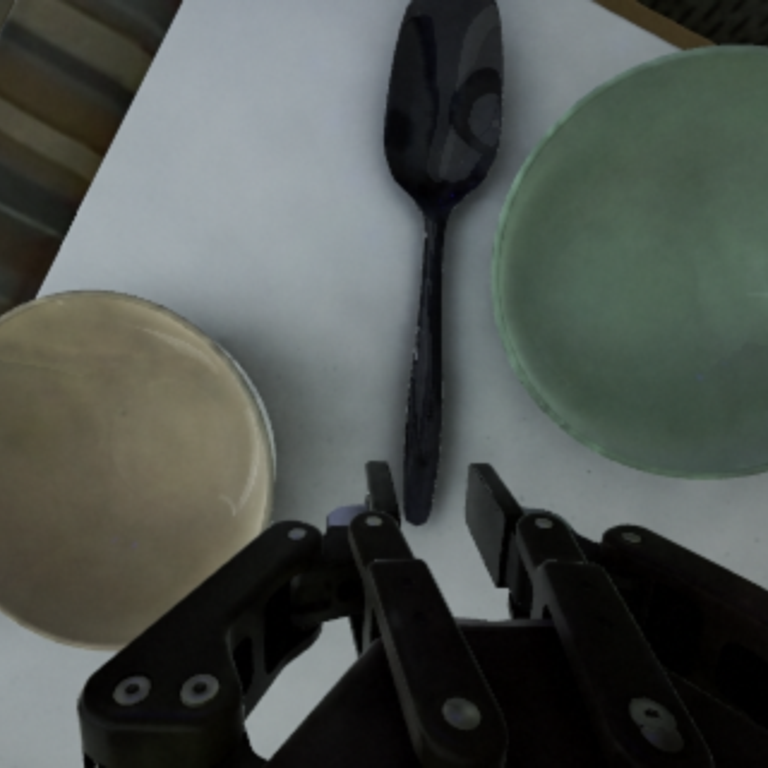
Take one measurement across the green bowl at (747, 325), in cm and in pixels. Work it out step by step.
Physical size ≈ 15.1 cm
Opposite edges: (720, 46), (720, 479)
Apparent size = 479 − 46 = 433 px
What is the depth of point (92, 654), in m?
0.291
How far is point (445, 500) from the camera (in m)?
0.264
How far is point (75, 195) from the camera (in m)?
0.330
